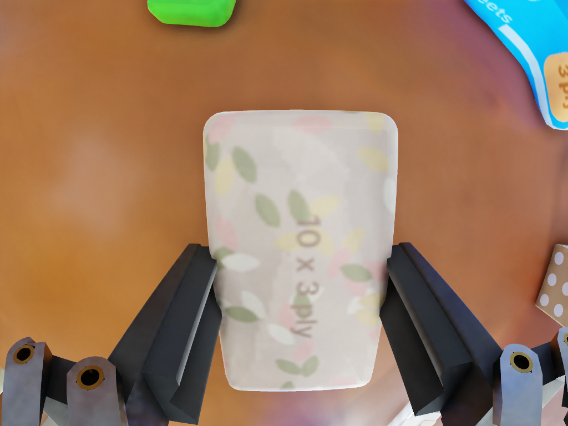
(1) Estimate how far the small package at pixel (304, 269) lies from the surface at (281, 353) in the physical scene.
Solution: 3.4 centimeters
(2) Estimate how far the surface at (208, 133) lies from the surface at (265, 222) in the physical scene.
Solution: 3.1 centimeters
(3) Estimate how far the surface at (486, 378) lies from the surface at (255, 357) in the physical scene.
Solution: 7.7 centimeters
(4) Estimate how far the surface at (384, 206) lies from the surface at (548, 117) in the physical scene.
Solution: 16.3 centimeters
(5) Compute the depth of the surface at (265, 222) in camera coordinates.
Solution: 8.6 centimeters
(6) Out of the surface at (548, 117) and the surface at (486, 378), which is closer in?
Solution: the surface at (486, 378)
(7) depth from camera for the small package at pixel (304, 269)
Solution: 8.9 centimeters
